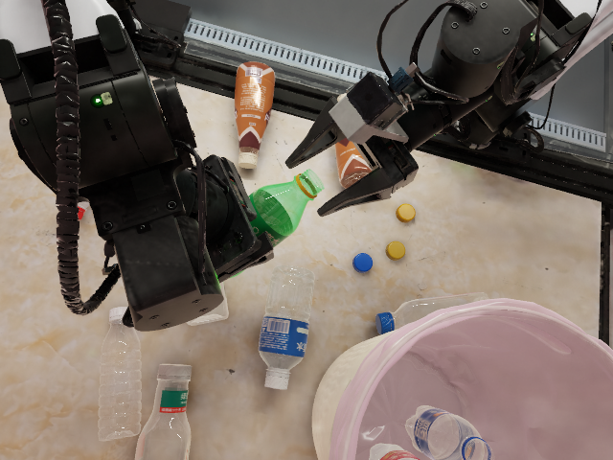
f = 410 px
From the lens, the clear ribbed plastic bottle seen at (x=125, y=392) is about 0.49 meters away.
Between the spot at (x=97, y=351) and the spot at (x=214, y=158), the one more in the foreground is the spot at (x=214, y=158).
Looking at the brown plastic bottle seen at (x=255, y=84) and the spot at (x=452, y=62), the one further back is the brown plastic bottle seen at (x=255, y=84).
